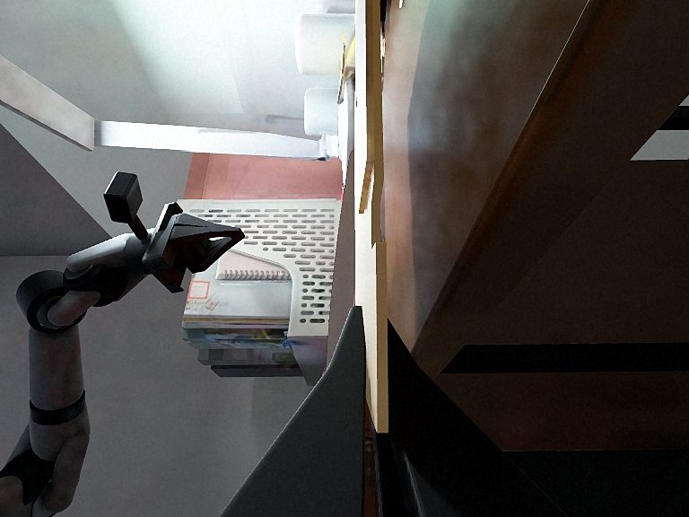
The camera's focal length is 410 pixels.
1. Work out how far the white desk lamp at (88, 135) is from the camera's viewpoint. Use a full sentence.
The range from the camera to the white desk lamp at (88, 135) is 55.5 cm.
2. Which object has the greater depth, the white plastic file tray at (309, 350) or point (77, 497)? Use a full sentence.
Between the white plastic file tray at (309, 350) and point (77, 497), the object deeper in the scene is point (77, 497).
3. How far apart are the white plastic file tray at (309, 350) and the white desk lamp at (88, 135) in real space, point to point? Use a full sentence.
The real-world distance between the white plastic file tray at (309, 350) and the white desk lamp at (88, 135) is approximately 43.9 cm.
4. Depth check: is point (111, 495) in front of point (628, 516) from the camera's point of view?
no
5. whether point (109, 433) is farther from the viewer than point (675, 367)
yes
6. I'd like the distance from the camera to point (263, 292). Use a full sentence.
From where the picture was taken, point (263, 292) is about 65.0 cm away.
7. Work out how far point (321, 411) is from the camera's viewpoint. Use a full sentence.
By my estimate, point (321, 411) is 7.0 cm from the camera.
